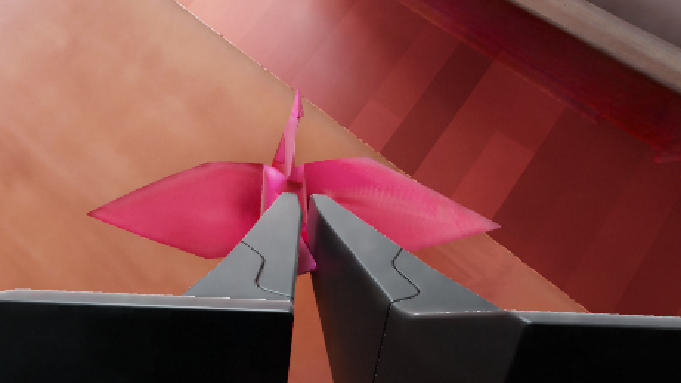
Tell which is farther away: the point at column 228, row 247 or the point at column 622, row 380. The point at column 228, row 247
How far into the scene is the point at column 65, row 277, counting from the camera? 17.8 centimetres
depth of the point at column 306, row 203 14.0 centimetres
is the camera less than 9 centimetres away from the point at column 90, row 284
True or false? False
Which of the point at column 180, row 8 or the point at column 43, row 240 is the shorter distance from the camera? The point at column 43, row 240
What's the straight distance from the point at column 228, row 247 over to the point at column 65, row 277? 10.9 centimetres
